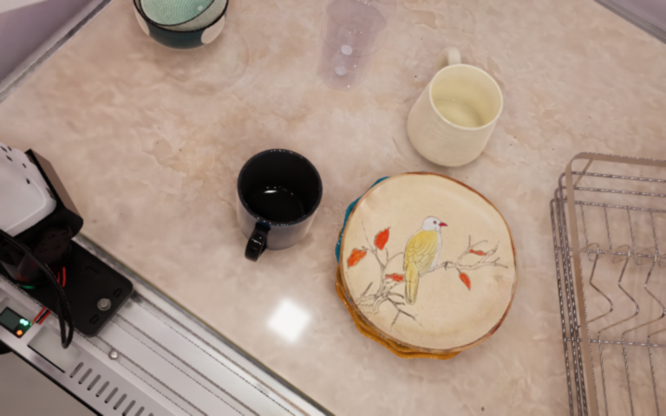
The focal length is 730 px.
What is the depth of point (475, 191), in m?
0.815
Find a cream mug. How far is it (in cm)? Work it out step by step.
Pixel: (467, 97)
Opposite edges: (431, 161), (478, 68)
Size in pixels = sqrt((478 - 431)^2 + (161 - 68)^2) = 104 px
True size: about 12.3 cm
Distance from the camera = focal length * true size / size in pixels = 730 * 12.3 / 104 = 86.3 cm
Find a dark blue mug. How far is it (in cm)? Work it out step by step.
Pixel: (284, 183)
Opposite edges: (279, 149), (279, 250)
Size in pixels = 250 - 149 = 101 px
True size: about 11.4 cm
Distance from the camera = focal length * true size / size in pixels = 730 * 11.4 / 101 = 82.4 cm
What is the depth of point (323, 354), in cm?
79.0
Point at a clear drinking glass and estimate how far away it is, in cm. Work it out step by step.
Pixel: (350, 74)
Opposite edges: (317, 47), (373, 63)
Size in pixels = sqrt((373 - 317)^2 + (63 - 47)^2) = 58 px
True size: about 7.0 cm
Distance from the camera = focal length * true size / size in pixels = 730 * 7.0 / 58 = 88.1 cm
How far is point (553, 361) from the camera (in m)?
0.826
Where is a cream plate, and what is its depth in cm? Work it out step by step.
Pixel: (414, 250)
Opposite edges: (342, 233), (515, 290)
Size in pixels = sqrt((515 - 342)^2 + (290 - 233)^2) = 182 px
True size: about 19.6 cm
Distance from the camera = focal length * true size / size in pixels = 730 * 19.6 / 182 = 78.6 cm
